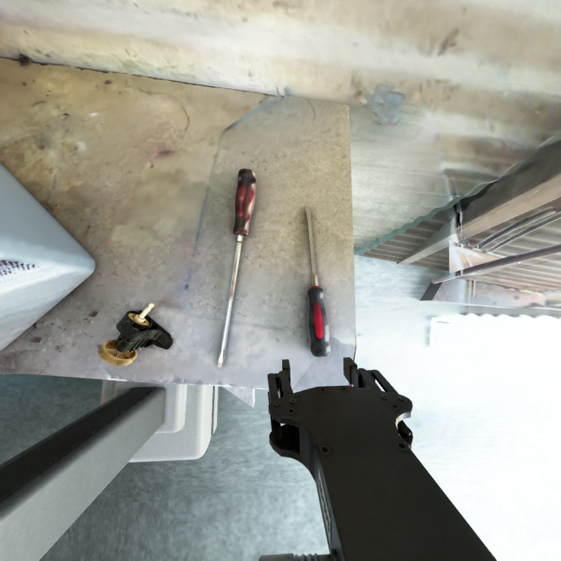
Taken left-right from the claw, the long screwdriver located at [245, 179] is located 8.8 centimetres left.
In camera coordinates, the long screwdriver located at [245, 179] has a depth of 28.4 centimetres.
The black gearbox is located 23.3 centimetres from the end effector's fingertips.
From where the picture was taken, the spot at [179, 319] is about 28.7 centimetres away.
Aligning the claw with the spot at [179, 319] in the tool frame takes 19.2 centimetres left and 2.5 centimetres up.
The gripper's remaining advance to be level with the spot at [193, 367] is 9.8 centimetres.
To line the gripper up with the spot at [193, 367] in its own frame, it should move 16.7 centimetres left and 4.6 centimetres down.
